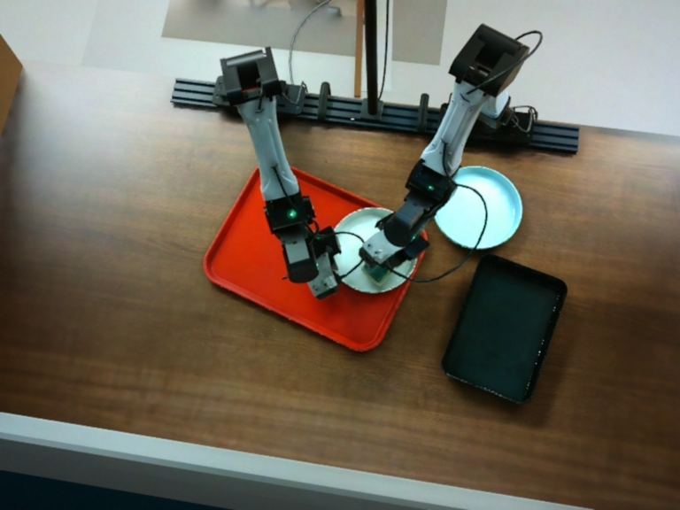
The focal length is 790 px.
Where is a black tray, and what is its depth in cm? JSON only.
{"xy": [494, 352], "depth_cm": 157.3}
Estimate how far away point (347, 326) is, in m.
1.608
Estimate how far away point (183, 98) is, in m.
1.777
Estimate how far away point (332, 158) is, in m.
1.727
